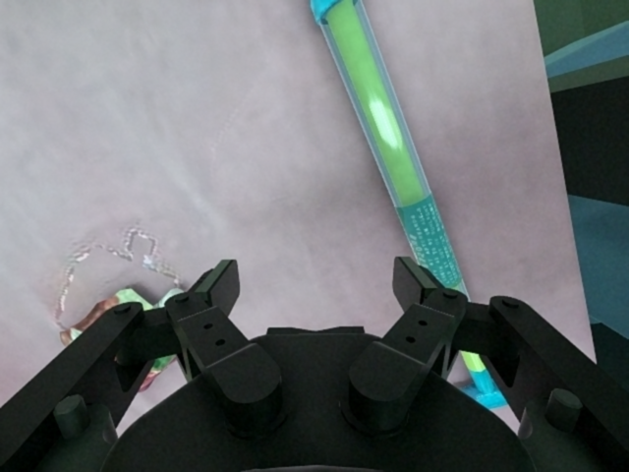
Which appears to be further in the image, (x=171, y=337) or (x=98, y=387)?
(x=171, y=337)

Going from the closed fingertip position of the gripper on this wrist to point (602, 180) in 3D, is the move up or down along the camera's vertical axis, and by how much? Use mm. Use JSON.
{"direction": "up", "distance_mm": 86}

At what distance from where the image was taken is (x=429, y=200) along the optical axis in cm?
19.6

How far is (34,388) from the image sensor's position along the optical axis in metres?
0.063

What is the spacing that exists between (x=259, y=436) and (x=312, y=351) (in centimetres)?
2.6

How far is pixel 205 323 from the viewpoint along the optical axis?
0.078m

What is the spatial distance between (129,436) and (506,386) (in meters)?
0.103

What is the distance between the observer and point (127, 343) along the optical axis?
92 millimetres

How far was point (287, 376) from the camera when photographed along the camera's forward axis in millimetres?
66

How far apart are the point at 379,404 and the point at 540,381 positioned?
2.00 inches

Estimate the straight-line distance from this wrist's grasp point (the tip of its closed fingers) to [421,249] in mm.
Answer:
103

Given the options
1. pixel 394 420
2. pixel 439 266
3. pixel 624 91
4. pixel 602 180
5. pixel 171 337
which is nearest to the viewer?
pixel 394 420

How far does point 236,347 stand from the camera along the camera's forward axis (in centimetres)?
6.8

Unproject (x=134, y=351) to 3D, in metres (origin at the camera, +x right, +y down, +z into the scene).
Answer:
(-0.064, 0.041, 0.094)

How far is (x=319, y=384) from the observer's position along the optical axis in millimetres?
64

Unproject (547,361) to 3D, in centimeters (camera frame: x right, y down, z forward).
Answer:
(6.0, 3.2, 6.8)

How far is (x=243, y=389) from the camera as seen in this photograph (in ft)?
0.173

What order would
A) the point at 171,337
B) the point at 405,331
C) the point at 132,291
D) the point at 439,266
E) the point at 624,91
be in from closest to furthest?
1. the point at 405,331
2. the point at 171,337
3. the point at 439,266
4. the point at 132,291
5. the point at 624,91

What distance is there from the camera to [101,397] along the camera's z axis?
0.238 ft

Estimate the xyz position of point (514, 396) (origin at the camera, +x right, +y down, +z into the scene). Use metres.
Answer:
(0.060, 0.048, 0.080)

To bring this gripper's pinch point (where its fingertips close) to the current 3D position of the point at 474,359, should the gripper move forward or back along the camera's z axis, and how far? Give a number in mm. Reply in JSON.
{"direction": "forward", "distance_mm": 96}

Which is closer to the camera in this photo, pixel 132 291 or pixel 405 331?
pixel 405 331

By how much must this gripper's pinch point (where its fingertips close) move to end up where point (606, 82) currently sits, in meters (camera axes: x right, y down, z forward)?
(0.302, -0.178, 0.123)

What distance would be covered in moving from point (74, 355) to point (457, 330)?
121 mm

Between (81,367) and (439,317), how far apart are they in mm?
99

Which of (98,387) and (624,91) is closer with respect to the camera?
(98,387)

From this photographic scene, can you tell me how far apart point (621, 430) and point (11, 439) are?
11.9 centimetres
